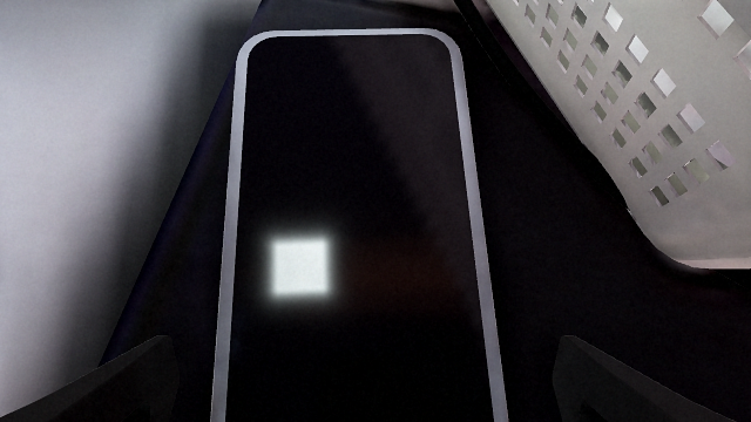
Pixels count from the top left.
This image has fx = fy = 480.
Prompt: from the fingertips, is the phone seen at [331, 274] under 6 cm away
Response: Yes.

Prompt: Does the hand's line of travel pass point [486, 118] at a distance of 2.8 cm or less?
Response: No.

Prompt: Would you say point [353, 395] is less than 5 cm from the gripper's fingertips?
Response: Yes.

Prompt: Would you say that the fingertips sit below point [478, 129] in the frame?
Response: Yes.

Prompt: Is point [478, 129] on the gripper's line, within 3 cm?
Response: No.

